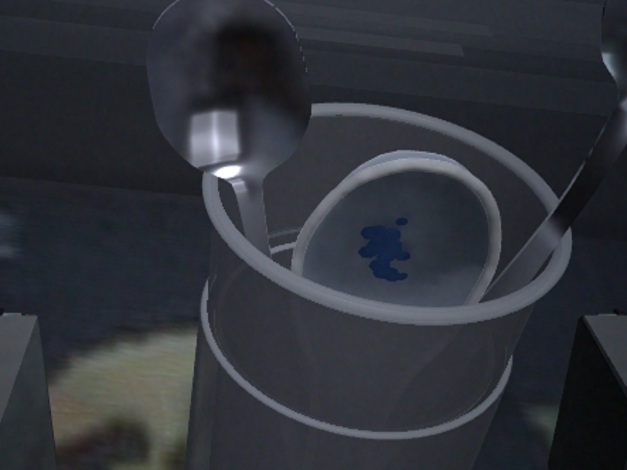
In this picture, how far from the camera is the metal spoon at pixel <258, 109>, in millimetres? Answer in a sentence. I'd estimate 195 mm.
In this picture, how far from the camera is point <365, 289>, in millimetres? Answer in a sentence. I'd estimate 213 mm.
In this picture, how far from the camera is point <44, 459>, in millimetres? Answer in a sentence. I'd estimate 120 mm.
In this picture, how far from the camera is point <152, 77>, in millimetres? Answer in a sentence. I'd estimate 183 mm.
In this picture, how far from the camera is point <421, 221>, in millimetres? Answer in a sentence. I'd estimate 197 mm.
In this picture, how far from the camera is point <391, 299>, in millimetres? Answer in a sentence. I'd estimate 215 mm.
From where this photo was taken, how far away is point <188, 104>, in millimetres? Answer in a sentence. The camera is 192 mm from point <188, 104>.
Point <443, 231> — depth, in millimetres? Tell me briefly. About 197 mm.
